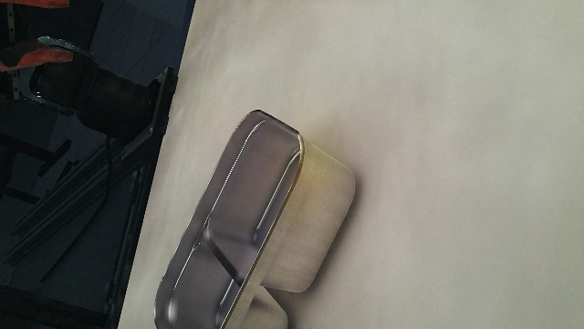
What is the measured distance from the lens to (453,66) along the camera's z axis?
522 millimetres

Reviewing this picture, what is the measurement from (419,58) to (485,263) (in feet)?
0.655

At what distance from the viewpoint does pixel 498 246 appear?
0.423 meters

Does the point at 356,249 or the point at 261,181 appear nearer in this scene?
the point at 356,249

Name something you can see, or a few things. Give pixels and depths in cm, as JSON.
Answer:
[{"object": "steel lunch box", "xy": [231, 249], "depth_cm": 62.8}, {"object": "cable", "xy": [109, 175], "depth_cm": 114.5}]

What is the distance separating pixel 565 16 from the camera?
44.7 centimetres

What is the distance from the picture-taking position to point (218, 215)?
0.661 metres

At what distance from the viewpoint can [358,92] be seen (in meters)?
0.621

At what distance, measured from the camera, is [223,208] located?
66.1 centimetres

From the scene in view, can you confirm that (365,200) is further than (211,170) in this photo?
No

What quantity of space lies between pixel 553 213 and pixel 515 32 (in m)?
0.143

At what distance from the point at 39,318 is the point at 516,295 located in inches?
28.50

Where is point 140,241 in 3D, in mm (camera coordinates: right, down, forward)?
(-200, 102, 938)

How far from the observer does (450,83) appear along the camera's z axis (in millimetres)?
518

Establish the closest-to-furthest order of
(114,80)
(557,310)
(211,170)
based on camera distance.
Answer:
(557,310)
(211,170)
(114,80)

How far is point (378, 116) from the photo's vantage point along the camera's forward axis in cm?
58.1

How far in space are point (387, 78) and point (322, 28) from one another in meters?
0.158

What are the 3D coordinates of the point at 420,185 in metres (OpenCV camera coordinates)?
(0.091, 0.015, 0.504)
